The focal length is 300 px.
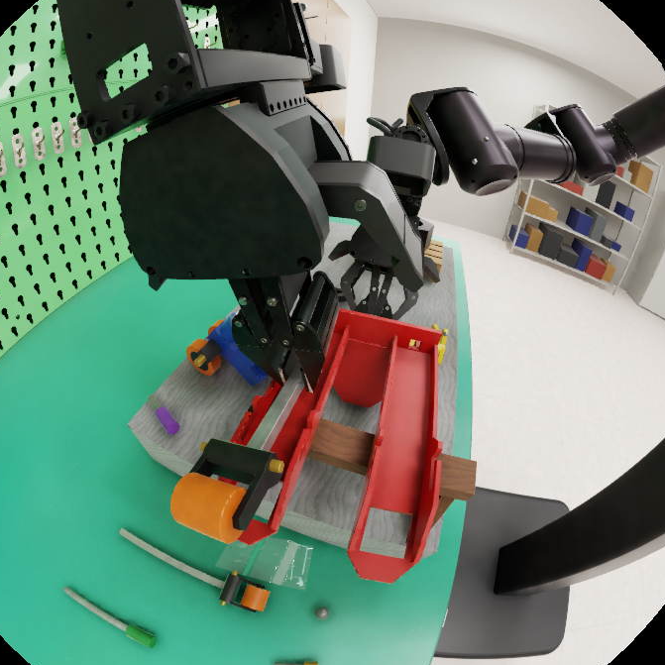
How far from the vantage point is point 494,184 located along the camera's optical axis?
0.282 m

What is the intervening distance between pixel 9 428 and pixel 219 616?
43.9cm

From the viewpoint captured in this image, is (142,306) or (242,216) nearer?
(242,216)

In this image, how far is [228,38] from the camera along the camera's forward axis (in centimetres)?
9.0

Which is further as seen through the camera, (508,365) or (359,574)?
(508,365)

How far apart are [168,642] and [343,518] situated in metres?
0.224

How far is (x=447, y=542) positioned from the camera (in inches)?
10.00

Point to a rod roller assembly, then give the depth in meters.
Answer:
(241,463), 0.105 meters

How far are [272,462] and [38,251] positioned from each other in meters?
0.730

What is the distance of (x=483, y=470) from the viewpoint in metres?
1.143

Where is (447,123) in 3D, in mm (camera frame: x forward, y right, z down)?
(263, 130, -232)

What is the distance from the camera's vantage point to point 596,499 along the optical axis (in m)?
0.380

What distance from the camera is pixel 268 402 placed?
0.596 feet

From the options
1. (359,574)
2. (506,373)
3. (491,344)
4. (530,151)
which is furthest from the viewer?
(491,344)

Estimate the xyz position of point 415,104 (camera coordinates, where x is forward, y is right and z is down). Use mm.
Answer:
(254, 93, -247)

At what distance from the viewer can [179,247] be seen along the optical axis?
0.288 ft

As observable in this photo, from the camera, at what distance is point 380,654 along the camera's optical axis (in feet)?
0.525

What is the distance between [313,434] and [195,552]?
21.1cm
